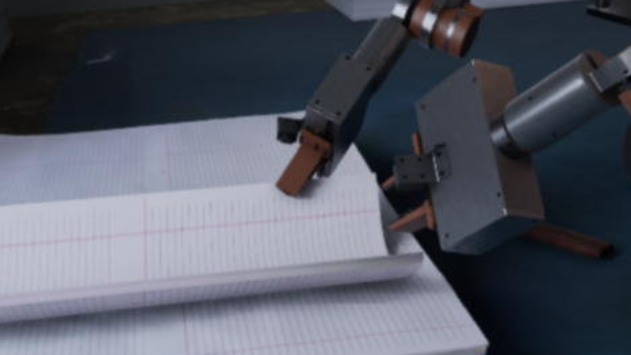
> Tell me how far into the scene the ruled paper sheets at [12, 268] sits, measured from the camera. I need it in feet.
approximately 3.4 feet
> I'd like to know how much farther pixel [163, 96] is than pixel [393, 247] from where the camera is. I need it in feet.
approximately 3.5 feet
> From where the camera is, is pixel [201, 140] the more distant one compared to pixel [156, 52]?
no
